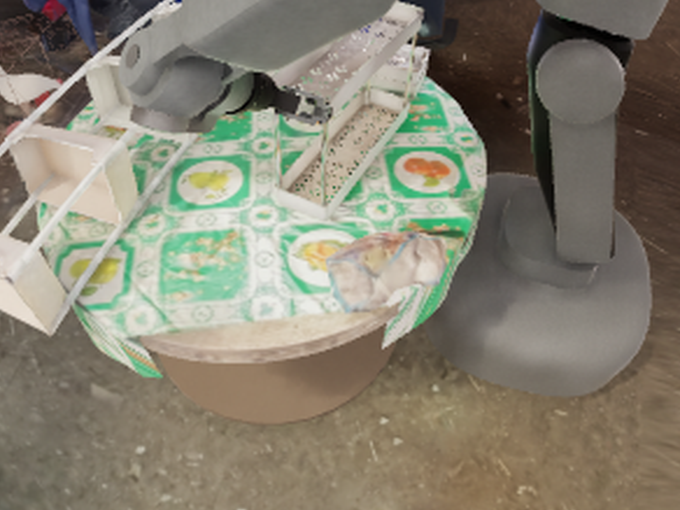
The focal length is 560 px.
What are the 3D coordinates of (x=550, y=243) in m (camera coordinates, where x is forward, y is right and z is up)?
(1.143, 0.452, 0.028)

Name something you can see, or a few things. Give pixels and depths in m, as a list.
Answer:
- patterned rag (369, 280): 0.819 m

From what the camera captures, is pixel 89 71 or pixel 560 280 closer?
pixel 89 71

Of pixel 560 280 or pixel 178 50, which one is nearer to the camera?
pixel 178 50

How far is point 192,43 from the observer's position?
1.324 ft

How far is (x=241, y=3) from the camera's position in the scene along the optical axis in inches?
14.44

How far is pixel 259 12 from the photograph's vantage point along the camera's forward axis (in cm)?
36.8

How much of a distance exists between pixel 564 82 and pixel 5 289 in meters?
0.941

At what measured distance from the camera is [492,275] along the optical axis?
1179mm

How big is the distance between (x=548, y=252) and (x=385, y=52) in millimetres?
569

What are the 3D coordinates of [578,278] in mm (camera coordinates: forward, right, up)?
(1118, 509, -46)

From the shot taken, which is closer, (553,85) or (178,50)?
(178,50)

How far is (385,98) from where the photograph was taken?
109.1 centimetres

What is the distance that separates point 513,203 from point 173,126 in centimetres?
90.8

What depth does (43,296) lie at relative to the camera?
729 mm

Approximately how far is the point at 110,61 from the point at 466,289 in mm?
862

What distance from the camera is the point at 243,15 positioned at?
0.371 m

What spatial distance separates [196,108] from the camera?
0.492 meters
